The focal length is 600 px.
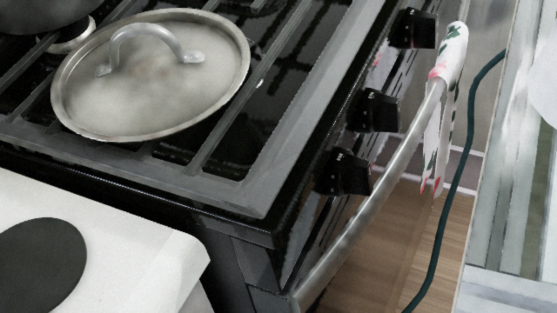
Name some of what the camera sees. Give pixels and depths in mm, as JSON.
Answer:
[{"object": "stove grate", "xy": [113, 160], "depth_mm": 522}, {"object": "steel saucepan lid", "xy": [154, 84], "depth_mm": 555}, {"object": "stove knob", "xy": [352, 176], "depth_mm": 597}, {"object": "hanging towel", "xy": [458, 43], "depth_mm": 798}]

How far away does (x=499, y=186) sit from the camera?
1.619 feet

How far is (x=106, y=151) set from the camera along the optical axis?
0.530 metres

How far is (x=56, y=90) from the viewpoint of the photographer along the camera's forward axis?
1.894 ft

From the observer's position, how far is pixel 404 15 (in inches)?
28.93

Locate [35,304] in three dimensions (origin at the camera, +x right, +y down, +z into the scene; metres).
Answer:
(-0.190, 0.116, 0.470)

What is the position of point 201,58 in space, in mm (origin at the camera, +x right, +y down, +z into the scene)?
(-73, -93, 572)

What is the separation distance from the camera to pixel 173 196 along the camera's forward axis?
534 mm

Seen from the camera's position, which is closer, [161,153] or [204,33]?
[161,153]

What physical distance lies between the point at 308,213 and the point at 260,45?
0.226 metres

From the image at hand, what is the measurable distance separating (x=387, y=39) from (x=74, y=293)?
0.414 metres

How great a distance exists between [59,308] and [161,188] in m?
0.123

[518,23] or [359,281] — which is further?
[359,281]

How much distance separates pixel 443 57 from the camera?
0.776m

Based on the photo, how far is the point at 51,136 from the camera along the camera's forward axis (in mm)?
553

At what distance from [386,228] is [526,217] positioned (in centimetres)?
53.8

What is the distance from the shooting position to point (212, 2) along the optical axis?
0.663m

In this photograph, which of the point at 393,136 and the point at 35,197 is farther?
the point at 393,136
